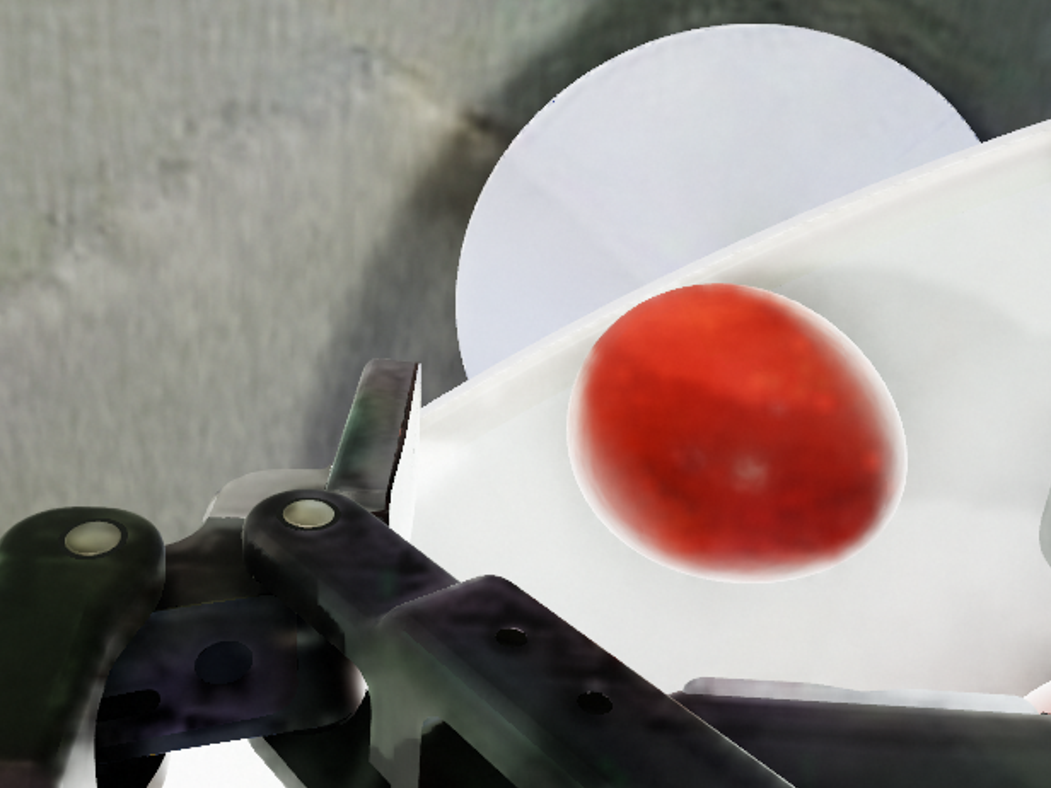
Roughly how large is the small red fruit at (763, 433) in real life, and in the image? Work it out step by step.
Physical size ~ 4.6 cm
Endpoints: (566, 433), (904, 433)
Size in pixels = 904 - 566 = 338 px
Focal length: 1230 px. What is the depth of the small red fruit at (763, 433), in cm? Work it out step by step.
Distance from the camera = focal length * physical size / size in pixels = 1230 * 4.6 / 338 = 16.7 cm
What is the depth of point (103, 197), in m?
1.28
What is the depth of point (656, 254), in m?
1.30
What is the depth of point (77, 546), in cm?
10.6
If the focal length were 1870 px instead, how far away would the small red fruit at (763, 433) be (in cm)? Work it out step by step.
Distance from the camera = focal length * physical size / size in pixels = 1870 * 4.6 / 338 = 25.4 cm
